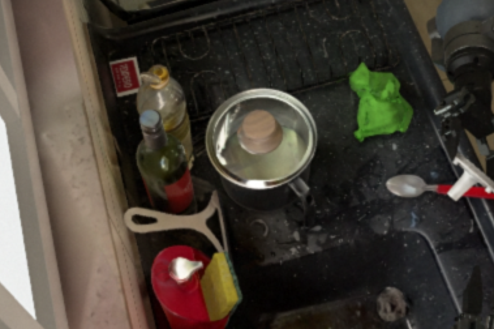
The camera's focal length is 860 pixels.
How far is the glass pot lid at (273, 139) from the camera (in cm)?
134.5
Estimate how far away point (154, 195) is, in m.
1.324
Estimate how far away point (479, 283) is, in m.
1.082
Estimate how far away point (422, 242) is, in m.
1.371
